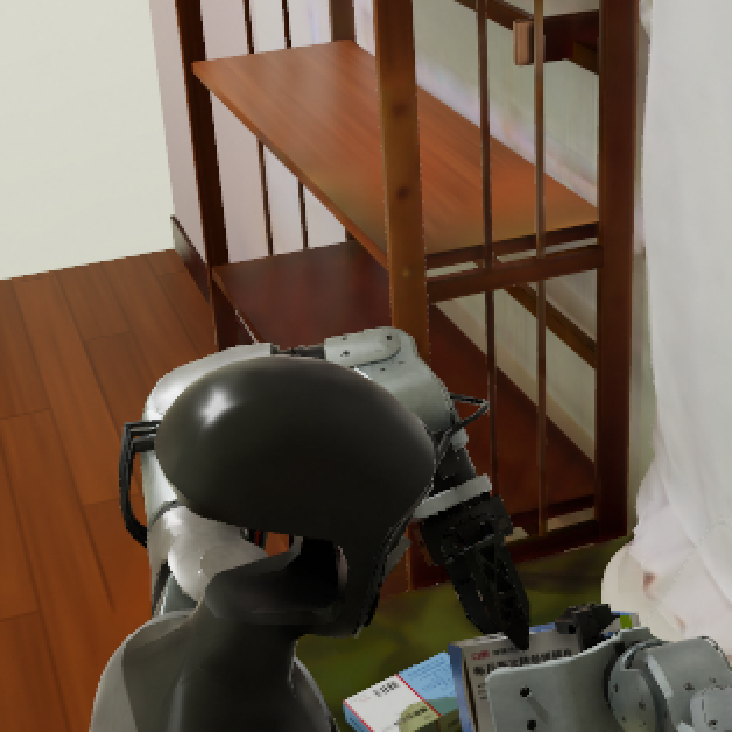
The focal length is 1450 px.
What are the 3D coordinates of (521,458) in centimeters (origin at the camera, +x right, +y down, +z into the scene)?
(17.0, 10.1, 159.3)

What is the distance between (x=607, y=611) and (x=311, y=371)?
1.059ft

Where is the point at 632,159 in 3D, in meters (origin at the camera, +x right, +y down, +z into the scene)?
(0.251, -0.194, 1.350)

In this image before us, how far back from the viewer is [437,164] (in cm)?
153.6

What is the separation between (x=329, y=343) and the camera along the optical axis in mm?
1058

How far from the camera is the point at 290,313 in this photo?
1.938 m

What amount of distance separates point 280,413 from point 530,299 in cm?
92.5

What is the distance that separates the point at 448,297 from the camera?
134.6 centimetres

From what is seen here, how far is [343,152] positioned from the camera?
1.585 meters

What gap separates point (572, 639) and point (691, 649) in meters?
0.178

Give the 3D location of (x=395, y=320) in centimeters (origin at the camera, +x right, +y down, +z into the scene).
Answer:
(2.7, -4.2, 133.5)

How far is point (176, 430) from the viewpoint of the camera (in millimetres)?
717

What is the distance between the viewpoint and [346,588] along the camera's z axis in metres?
0.733

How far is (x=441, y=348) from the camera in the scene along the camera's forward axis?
1827 millimetres

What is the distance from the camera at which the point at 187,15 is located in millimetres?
1910

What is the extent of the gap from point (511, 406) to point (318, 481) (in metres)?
1.012
